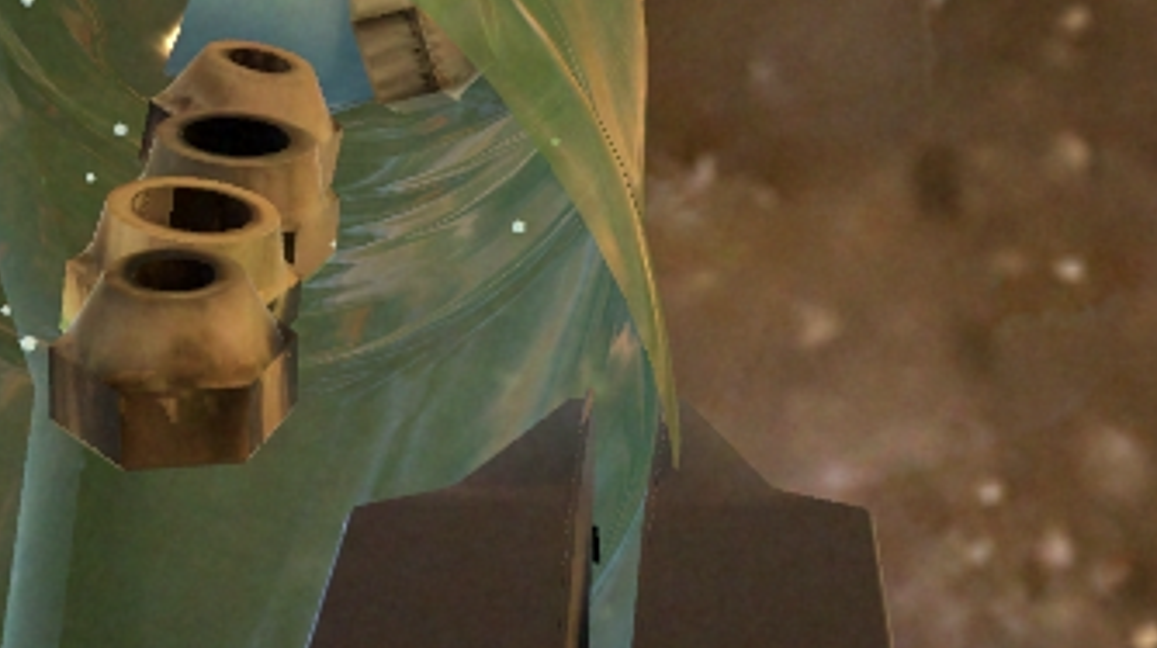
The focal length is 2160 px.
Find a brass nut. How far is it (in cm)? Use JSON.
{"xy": [181, 369], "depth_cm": 23.5}
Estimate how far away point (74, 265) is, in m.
0.262
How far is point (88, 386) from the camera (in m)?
0.237
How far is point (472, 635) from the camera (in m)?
0.104
